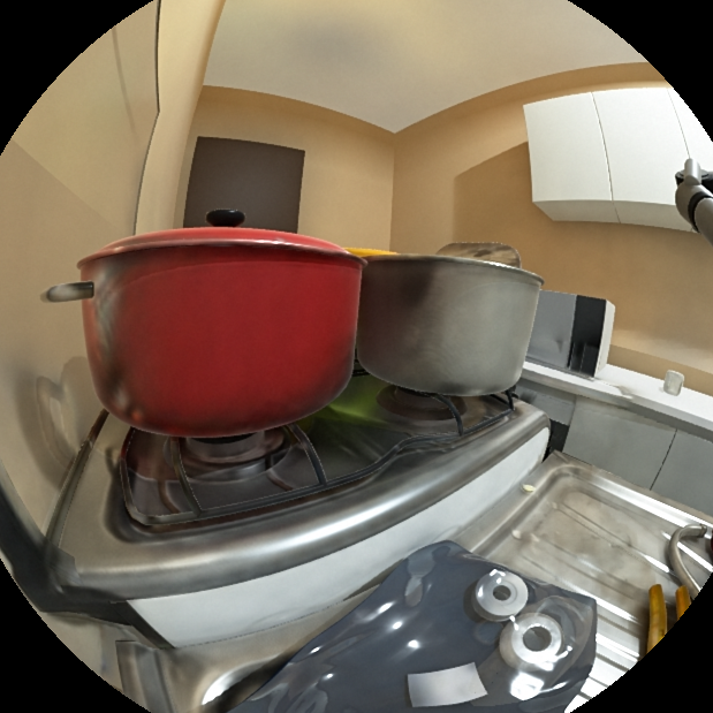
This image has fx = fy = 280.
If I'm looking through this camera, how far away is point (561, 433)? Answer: 120.8 centimetres.
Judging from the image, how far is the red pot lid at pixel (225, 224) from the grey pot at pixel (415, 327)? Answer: 19.8 centimetres.
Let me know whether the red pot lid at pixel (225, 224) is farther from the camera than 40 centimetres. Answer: No.
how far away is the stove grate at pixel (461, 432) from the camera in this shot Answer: 24.5 centimetres.
